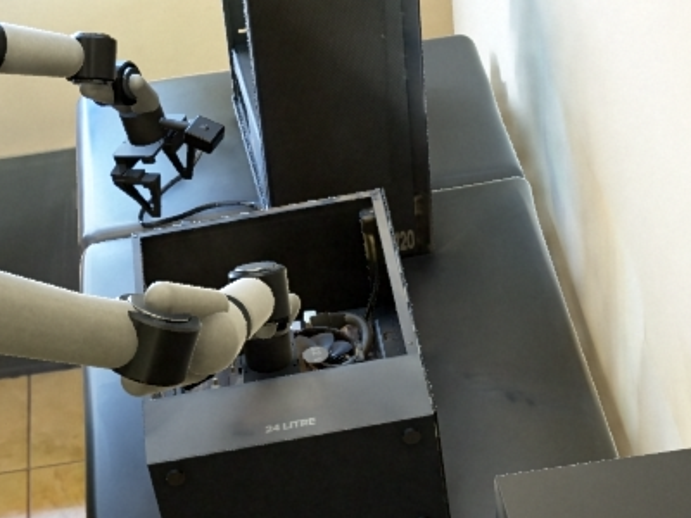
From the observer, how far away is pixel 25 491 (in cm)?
369.5

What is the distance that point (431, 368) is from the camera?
99.78 inches

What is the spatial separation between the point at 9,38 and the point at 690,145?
3.058 feet

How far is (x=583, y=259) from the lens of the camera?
260.7cm

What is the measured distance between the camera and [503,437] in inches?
95.26

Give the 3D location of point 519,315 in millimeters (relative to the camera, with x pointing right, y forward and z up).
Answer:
(223, 2603, -72)

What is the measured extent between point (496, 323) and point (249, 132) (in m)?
0.56

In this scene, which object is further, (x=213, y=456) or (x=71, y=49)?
(x=71, y=49)

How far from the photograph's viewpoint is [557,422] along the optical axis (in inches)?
95.78

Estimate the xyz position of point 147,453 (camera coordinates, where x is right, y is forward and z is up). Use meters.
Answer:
(-0.215, 2.179, -0.211)

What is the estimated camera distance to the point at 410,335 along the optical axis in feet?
7.47

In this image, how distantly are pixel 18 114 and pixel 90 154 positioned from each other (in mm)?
703

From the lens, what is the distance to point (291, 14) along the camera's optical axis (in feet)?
8.15

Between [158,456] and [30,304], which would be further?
[158,456]

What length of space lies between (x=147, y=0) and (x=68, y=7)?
0.14 m

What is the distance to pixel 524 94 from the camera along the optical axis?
114.87 inches

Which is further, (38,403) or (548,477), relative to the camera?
(38,403)

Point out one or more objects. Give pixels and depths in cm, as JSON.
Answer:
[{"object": "black computer case", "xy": [361, 420], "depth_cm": 217.7}]
